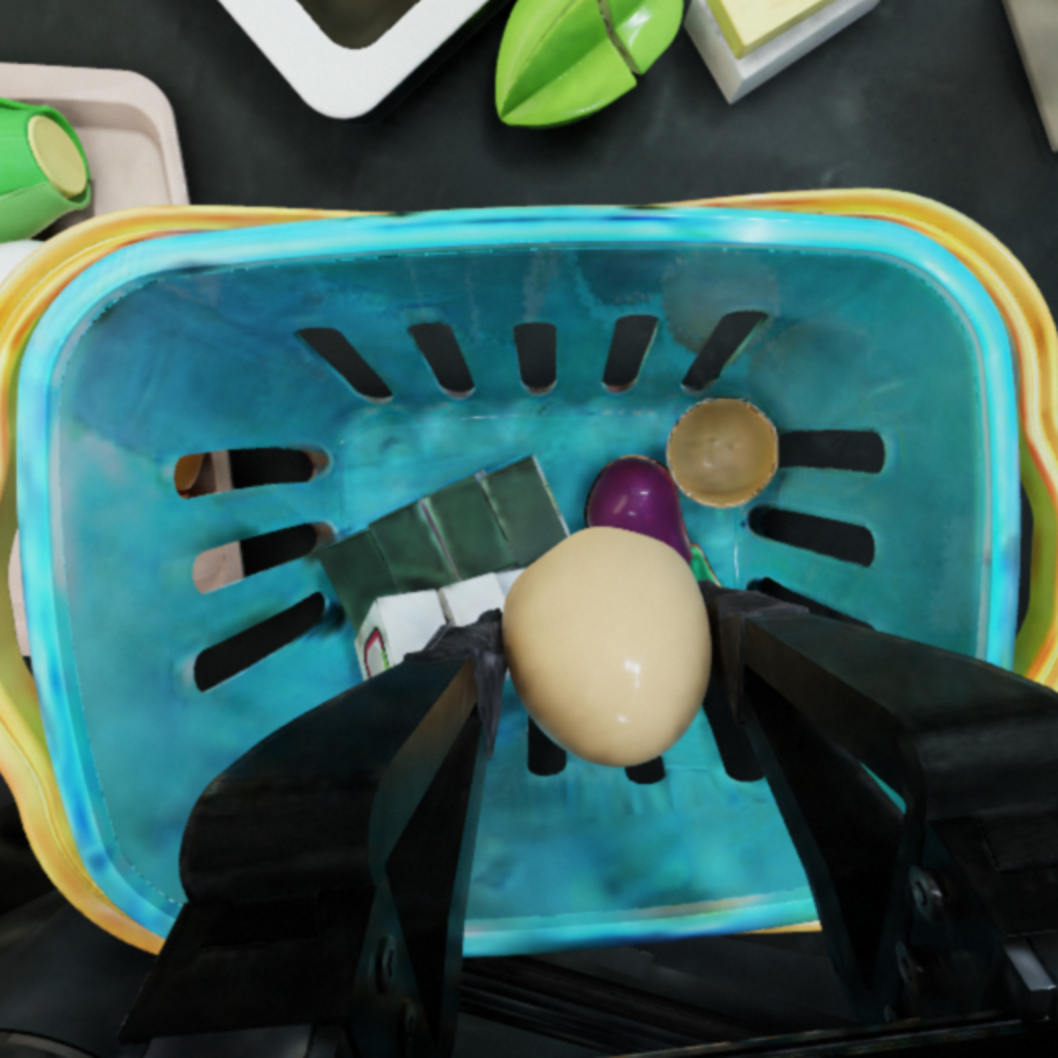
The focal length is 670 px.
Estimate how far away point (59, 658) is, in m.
0.161
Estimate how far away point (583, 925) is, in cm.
17.5
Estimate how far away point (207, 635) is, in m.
0.213
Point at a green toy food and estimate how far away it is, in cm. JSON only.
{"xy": [555, 87], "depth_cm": 24.7}
